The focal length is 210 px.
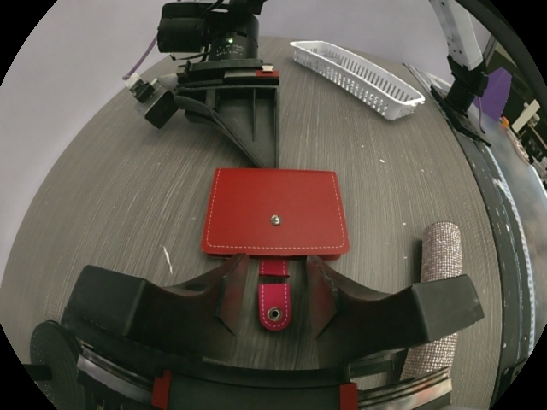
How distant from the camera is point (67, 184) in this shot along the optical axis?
18.6 centimetres

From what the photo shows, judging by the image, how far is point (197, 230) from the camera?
0.16m

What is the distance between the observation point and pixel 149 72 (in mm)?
359

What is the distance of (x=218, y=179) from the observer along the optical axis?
16.5cm

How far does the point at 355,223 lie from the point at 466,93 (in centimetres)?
42.5

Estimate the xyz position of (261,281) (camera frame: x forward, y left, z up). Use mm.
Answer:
(143, 9, -56)

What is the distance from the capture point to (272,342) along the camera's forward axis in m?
0.12

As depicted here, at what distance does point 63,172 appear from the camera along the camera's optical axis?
0.20 metres

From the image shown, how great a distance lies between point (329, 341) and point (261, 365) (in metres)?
0.06

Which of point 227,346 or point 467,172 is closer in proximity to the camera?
point 227,346

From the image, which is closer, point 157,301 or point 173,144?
point 157,301

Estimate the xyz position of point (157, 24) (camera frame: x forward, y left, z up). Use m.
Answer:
(0.351, 0.327, 0.511)

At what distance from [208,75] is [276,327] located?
0.22 meters

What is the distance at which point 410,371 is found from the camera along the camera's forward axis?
83 millimetres

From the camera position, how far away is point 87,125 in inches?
10.13

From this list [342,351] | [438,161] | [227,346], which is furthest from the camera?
[438,161]

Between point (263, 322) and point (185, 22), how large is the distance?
0.29 meters

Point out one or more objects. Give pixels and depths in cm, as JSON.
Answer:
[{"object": "white plastic basket", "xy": [398, 110], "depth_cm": 23.4}, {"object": "red card holder", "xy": [314, 221], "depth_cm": 14.7}]
